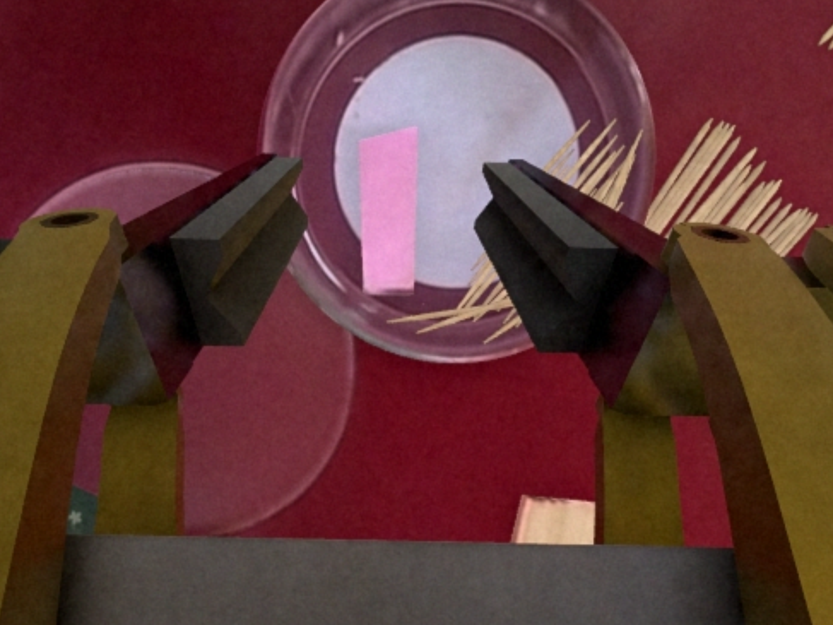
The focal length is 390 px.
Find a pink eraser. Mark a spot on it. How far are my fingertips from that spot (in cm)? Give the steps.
Where the fingertips would meet: at (392, 188), depth ≈ 12.3 cm
Pink eraser: at (399, 163), depth ≈ 14.1 cm
Ahead = object depth - fingertip depth = 14.1 - 12.3 = 1.8 cm
Right of the fingertips ≈ 0.3 cm
Down from the fingertips ≈ -1.7 cm
Straight-line distance = √(ahead² + right² + down²) = √(1.8² + 0.3² + (-1.7)²) = 2.5 cm
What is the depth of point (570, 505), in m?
0.156
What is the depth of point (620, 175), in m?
0.146
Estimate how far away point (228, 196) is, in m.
0.079
